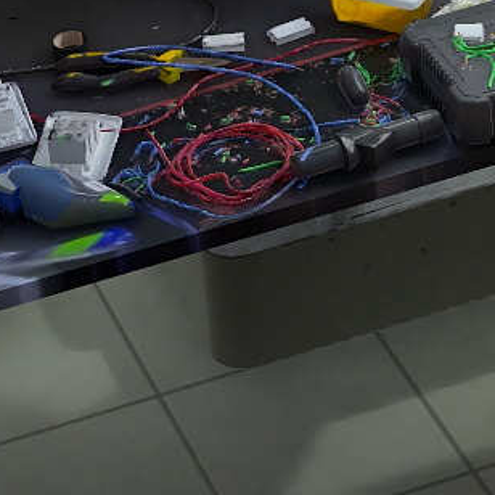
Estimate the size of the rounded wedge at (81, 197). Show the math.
True size ≈ 11.0 cm
Opposite edges: (19, 197), (124, 197)
Size in pixels = 124 - 19 = 105 px
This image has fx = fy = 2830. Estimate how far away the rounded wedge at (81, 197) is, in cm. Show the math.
Distance from the camera = focal length × true size / size in pixels = 2830 × 11.0 / 105 = 296.5 cm
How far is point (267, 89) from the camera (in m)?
3.09
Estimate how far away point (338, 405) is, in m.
3.76
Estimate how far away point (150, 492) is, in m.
3.67
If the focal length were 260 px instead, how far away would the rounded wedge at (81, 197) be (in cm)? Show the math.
Distance from the camera = focal length × true size / size in pixels = 260 × 11.0 / 105 = 27.2 cm
